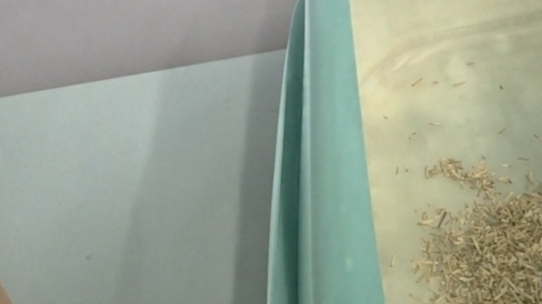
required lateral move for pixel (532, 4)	right
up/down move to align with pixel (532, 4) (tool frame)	10.4 cm down
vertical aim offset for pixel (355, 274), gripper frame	9.1 cm down
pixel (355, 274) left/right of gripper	right
